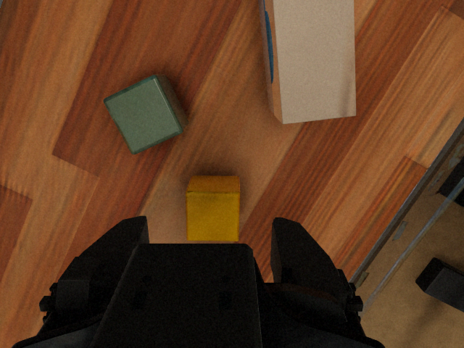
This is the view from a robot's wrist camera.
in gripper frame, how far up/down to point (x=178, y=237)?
The gripper should go 3.5cm down.

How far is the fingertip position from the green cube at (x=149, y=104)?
About 6.9cm from the green cube at (x=149, y=104).

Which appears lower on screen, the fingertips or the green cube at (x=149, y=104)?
In the camera image, the fingertips appear lower than the green cube at (x=149, y=104).

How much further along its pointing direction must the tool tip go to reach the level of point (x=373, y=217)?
5.7cm more.

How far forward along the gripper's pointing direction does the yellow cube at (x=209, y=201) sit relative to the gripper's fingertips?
2.9cm more.

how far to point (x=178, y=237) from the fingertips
That's about 7.0cm.

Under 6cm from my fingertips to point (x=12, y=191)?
no

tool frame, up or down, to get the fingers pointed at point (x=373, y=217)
Shift down.

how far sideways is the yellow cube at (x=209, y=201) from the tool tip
0.3cm to the left, roughly.

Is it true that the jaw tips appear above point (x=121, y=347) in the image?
Yes.

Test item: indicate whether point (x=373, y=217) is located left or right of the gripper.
Right!

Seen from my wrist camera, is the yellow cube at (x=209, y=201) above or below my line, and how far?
It's 0.3cm up.

